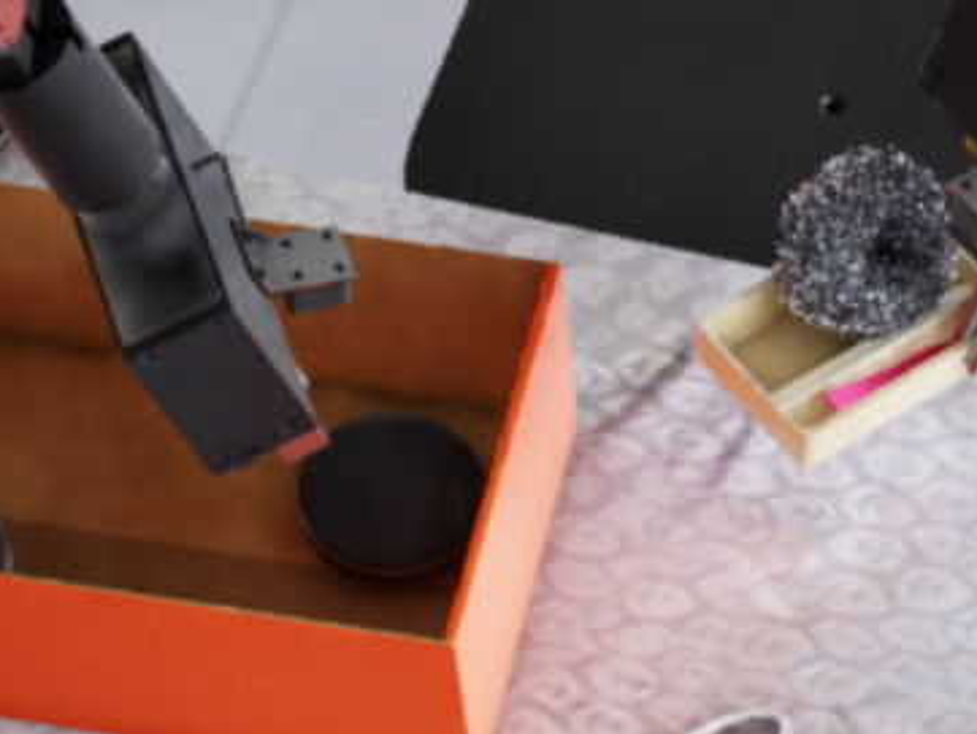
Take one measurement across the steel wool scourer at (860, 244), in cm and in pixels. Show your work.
True size ≈ 7.1 cm
Endpoints: (839, 157), (884, 338)
Apparent size = √((884 - 839)² + (338 - 157)²) = 187 px
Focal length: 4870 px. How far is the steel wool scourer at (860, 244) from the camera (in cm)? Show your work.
Distance = focal length · true size / apparent size = 4870 · 7.1 / 187 = 184.9 cm
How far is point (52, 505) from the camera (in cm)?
199.7
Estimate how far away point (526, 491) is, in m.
1.930
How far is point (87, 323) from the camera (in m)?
2.029
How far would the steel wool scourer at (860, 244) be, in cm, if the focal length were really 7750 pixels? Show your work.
Distance = focal length · true size / apparent size = 7750 · 7.1 / 187 = 294.3 cm
